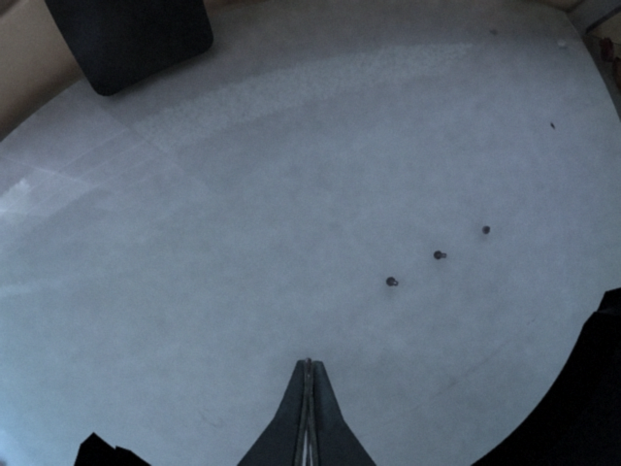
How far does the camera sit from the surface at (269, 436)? ~6.2 centimeters
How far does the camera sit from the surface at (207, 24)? ~11.0 centimeters
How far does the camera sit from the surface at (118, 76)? ~11.0 centimeters
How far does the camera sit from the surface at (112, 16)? ~8.3 centimeters
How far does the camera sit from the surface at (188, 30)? ~10.8 centimeters
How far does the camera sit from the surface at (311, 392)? ~8.3 centimeters
